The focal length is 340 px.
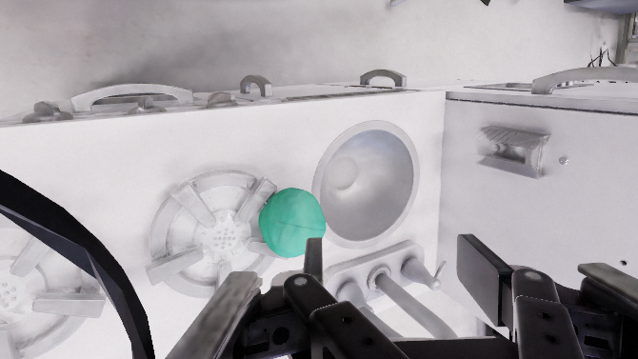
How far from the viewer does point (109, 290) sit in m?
0.08

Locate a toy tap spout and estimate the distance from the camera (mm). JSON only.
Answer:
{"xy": [405, 300], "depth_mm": 399}

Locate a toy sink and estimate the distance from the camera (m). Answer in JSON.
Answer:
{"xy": [365, 212], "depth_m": 0.485}

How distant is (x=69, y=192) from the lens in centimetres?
27.8

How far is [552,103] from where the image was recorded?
337 millimetres

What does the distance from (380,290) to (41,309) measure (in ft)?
1.14

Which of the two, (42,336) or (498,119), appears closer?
(42,336)

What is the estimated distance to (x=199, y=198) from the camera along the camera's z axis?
0.30m

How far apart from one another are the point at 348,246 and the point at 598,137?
0.28 m

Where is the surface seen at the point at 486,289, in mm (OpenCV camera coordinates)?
(64, 41, 136)

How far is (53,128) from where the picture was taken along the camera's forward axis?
0.852 ft

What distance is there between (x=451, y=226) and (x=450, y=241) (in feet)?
0.08

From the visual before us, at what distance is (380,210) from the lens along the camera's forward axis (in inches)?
19.03

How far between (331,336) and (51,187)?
0.939 ft

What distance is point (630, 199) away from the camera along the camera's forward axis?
298mm

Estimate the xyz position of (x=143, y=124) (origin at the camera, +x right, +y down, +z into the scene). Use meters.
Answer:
(-0.151, -0.049, 0.288)

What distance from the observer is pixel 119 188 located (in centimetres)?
29.4

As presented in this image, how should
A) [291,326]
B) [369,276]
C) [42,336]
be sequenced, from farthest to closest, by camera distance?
[369,276] > [42,336] > [291,326]

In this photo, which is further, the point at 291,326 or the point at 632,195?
the point at 632,195
